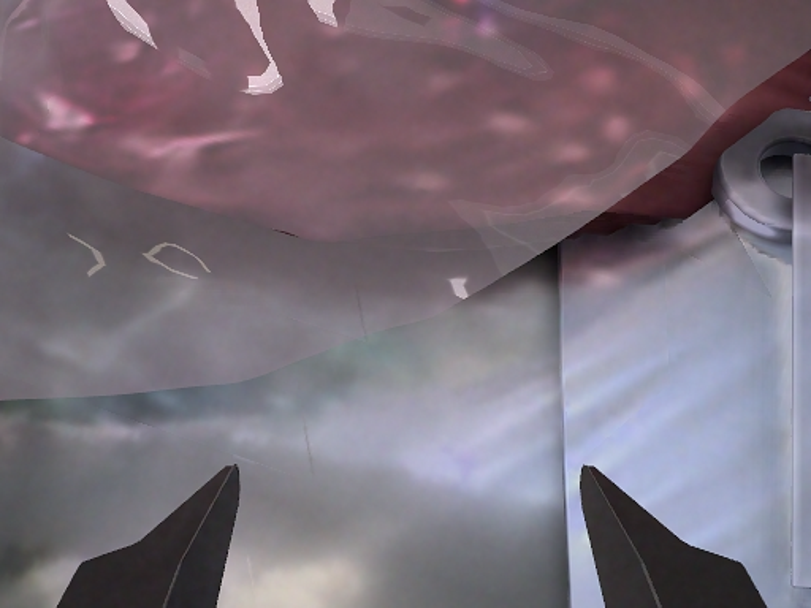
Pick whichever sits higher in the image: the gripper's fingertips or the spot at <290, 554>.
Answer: the gripper's fingertips
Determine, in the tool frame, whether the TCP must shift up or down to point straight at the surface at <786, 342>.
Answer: down
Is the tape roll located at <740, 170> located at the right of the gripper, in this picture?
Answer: yes
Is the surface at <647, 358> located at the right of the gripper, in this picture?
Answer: yes
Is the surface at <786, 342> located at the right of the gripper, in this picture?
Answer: yes
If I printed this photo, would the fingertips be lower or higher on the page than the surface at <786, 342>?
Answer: lower
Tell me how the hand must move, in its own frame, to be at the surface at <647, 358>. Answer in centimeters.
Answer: 7.7 centimeters right, 4.2 centimeters down, 13.6 centimeters forward
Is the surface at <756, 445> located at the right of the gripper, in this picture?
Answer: yes
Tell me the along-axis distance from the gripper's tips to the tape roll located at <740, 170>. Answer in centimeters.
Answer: 15.4 centimeters
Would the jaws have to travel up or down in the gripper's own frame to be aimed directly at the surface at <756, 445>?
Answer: down
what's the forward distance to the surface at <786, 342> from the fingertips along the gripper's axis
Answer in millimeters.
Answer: 136 millimeters
